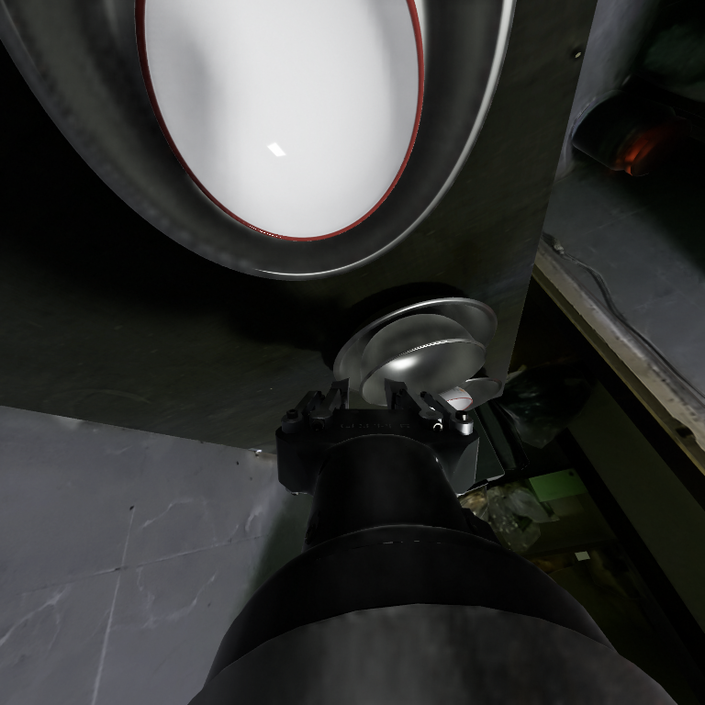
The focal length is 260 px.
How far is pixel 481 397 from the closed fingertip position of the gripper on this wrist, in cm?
30.5

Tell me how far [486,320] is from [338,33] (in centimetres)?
21.4

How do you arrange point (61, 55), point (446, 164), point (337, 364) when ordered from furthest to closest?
point (337, 364), point (446, 164), point (61, 55)

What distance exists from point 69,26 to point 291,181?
7.5 centimetres

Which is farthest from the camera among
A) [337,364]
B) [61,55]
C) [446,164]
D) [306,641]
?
[337,364]

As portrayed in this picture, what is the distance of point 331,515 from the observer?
0.064 metres

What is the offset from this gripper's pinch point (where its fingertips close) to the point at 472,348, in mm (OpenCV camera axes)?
(106, -29, 22)

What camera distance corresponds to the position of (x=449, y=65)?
10.6 cm

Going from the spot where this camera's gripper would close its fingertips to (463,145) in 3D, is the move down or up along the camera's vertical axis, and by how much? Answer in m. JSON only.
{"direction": "up", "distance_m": 0.119}

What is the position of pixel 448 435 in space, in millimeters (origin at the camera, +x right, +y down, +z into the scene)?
(43, 37, 115)

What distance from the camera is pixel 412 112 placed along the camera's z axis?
0.094 meters

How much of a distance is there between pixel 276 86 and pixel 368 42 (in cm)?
3.7

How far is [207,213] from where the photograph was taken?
13.4cm

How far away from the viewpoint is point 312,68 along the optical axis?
99 mm

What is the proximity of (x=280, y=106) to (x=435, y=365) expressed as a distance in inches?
10.37

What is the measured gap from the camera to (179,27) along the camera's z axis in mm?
77

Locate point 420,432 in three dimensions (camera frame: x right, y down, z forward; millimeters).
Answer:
(31, 36, 117)

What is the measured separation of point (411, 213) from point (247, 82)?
89 mm

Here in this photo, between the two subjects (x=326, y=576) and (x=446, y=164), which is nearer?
(x=326, y=576)

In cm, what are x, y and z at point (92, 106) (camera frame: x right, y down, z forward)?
(-9.2, -8.7, 9.1)

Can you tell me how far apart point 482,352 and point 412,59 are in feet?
0.665

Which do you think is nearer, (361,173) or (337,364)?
(361,173)

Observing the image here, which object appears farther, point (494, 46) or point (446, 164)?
point (446, 164)

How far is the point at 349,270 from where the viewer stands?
16.2 centimetres

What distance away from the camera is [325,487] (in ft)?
0.254

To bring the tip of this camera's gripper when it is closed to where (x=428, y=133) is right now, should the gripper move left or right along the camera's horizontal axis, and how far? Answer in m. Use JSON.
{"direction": "right", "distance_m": 0.024}

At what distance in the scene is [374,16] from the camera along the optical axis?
0.274ft
